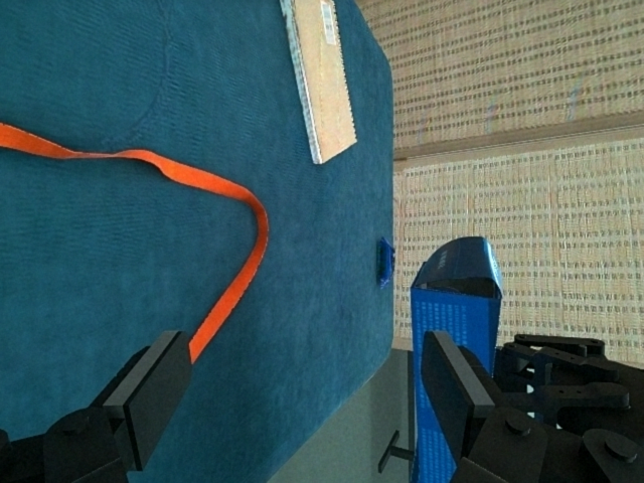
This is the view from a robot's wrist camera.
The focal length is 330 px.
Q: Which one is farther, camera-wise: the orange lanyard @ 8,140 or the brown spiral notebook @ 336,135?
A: The farther one is the brown spiral notebook.
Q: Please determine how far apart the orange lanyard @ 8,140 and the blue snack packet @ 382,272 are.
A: Roughly 61.4 centimeters.
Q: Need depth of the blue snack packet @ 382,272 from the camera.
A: The blue snack packet @ 382,272 sits about 69.8 centimeters away.
